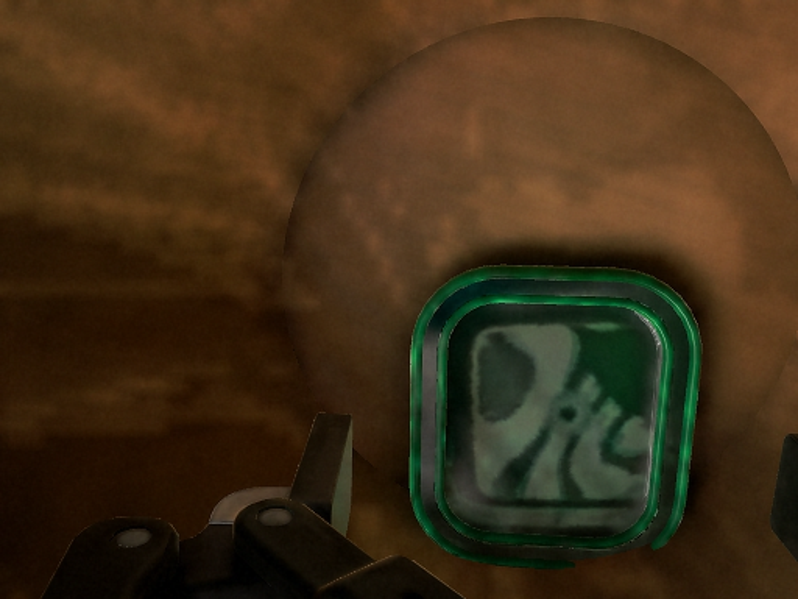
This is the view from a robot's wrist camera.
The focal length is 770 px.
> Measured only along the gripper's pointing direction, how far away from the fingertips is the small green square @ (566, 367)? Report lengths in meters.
Still 0.05 meters.
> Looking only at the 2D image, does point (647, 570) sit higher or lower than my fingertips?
Point (647, 570) is lower in the 2D image.
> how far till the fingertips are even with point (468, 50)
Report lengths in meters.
Approx. 0.05 meters.
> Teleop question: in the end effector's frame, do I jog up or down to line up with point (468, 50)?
Go up.
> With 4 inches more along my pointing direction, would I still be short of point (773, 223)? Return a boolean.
false
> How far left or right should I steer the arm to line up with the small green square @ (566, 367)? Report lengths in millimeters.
That's 12 millimeters right.
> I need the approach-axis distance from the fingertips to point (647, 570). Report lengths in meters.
Around 0.04 meters forward.
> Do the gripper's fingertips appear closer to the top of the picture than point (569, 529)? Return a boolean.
True.
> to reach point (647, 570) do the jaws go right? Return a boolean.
true
